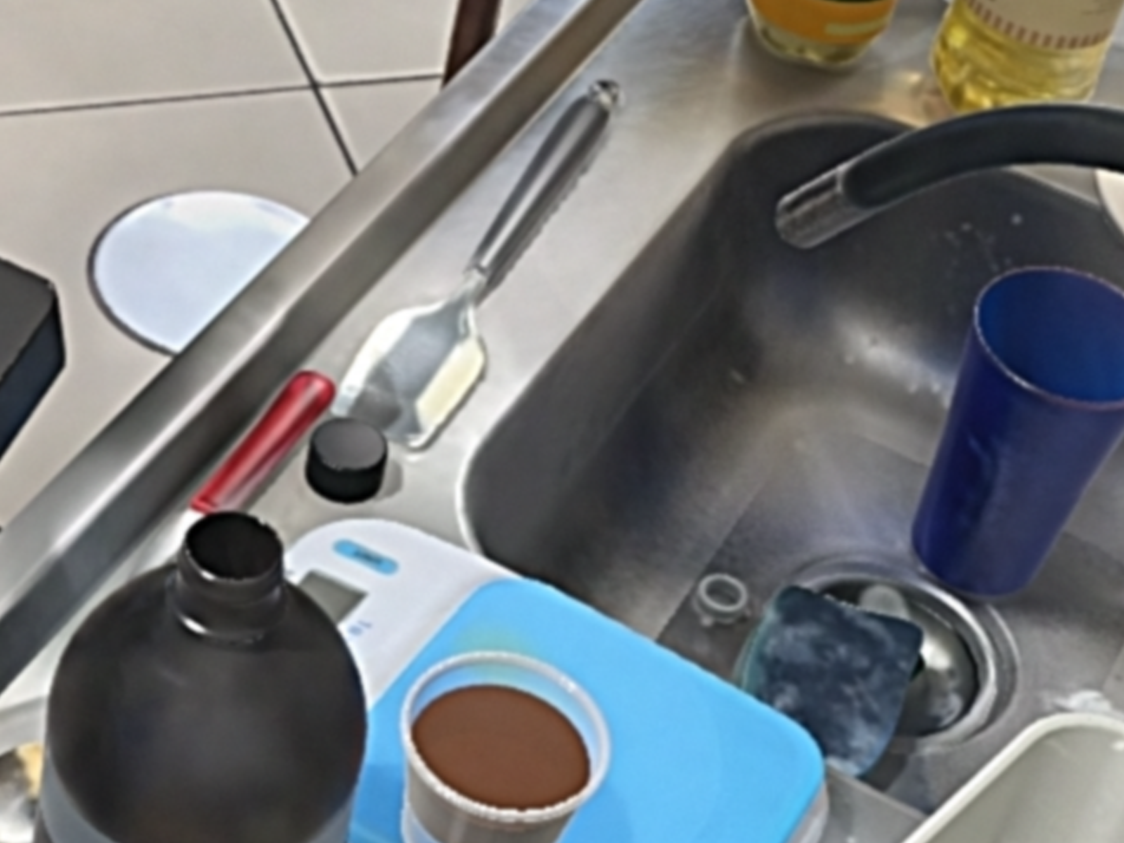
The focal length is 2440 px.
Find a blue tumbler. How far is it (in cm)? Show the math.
Position in the image: (1061, 383)
Opposite edges: (922, 563), (1107, 282)
Apparent size = √((1107 - 922)² + (563 - 282)²) = 336 px
Real size ≈ 15.1 cm
Distance = focal length × real size / apparent size = 2440 × 15.1 / 336 = 109.7 cm
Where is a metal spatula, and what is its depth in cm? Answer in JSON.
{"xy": [402, 374], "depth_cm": 98.5}
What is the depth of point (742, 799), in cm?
80.5
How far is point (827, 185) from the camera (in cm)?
85.1
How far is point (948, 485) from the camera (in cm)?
107.2
